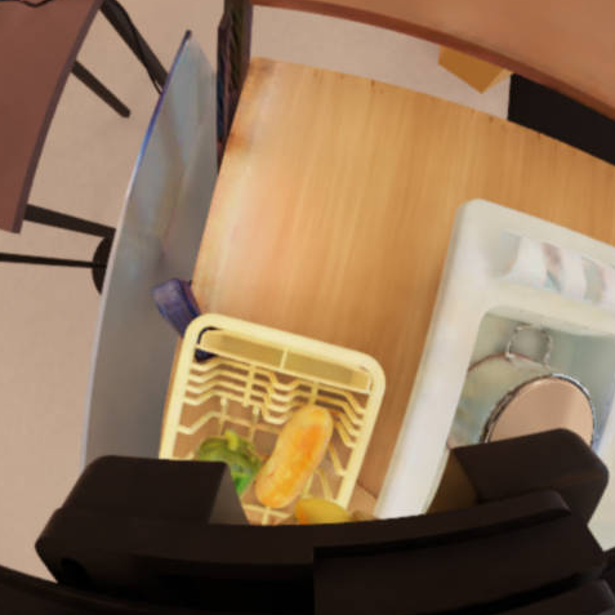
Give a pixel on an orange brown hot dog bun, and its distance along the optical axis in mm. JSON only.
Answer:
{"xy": [288, 455], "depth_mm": 278}

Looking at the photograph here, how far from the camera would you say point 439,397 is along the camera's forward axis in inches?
8.86

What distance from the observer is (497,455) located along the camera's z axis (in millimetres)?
45

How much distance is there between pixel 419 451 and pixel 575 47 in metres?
0.303

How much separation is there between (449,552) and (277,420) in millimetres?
241

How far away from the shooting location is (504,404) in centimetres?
21.1

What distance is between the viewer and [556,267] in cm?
20.3

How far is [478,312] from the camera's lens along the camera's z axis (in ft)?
0.728

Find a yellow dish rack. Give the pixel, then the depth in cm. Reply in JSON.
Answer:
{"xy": [289, 359], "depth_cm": 29.1}

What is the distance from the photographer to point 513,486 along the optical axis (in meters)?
0.040

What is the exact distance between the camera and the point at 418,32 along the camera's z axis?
0.736 feet

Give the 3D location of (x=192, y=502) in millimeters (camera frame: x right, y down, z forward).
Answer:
(-13, 22, 41)

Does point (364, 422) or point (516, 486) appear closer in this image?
point (516, 486)

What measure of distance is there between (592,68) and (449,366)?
9.54 inches

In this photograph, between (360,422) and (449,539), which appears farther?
(360,422)

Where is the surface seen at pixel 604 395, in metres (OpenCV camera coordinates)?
(0.209, 0.065, 0.234)

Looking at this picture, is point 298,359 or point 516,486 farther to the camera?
point 298,359

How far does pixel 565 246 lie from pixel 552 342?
3.48 inches

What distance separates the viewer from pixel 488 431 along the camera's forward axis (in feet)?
0.696
